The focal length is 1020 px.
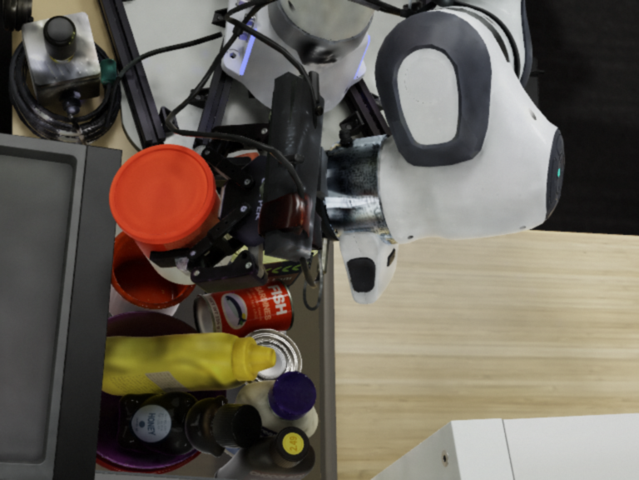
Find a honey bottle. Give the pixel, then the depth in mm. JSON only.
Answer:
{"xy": [182, 414], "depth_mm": 942}

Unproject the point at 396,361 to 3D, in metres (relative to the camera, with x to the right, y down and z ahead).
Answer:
(0.085, 0.134, 1.136)

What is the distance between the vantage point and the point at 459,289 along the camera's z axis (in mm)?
1197

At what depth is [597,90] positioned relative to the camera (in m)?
2.56

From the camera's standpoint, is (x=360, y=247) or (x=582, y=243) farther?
(x=582, y=243)

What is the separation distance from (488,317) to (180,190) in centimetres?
47.5

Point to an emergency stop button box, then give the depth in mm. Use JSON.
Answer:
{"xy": [71, 54], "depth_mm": 1140}

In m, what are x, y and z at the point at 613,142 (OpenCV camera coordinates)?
(0.719, -0.237, 2.499)

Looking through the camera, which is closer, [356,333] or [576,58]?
[356,333]

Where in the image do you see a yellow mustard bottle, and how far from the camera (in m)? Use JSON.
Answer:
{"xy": [146, 367], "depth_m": 0.941}

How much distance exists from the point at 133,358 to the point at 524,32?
1.490ft

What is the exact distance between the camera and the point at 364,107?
131.4 centimetres

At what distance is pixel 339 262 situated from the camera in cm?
117.1

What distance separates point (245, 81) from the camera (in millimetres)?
1256

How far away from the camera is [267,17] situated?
46.94 inches

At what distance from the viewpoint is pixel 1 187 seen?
936 millimetres

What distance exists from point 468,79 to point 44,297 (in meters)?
0.42

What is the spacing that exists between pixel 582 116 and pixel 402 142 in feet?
6.10

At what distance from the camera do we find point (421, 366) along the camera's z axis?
1.14 meters
